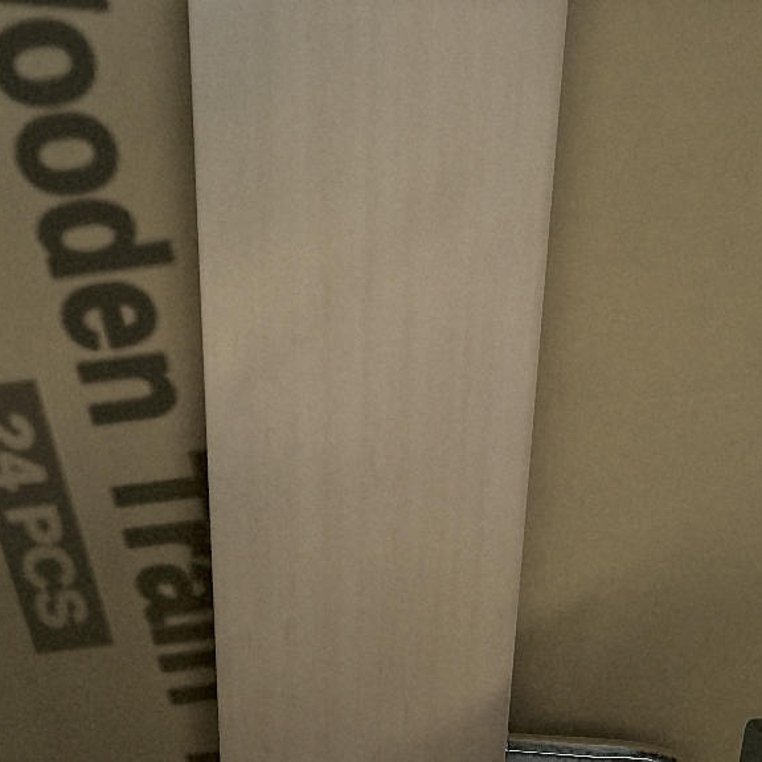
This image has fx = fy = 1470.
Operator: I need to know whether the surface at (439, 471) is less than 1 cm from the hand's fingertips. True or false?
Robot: False
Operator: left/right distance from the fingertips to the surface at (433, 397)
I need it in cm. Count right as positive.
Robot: +0.7
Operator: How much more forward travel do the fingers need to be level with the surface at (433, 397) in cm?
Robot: 2.5
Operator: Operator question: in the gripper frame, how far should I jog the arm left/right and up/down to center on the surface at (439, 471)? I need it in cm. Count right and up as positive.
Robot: (+0.8, +1.2)
